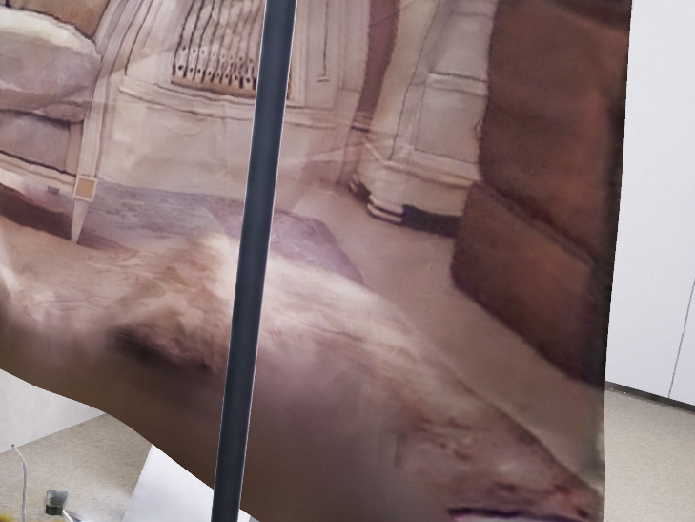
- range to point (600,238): 82.9 centimetres
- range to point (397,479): 93.0 centimetres
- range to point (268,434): 97.4 centimetres
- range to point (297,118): 94.9 centimetres
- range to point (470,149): 85.5 centimetres
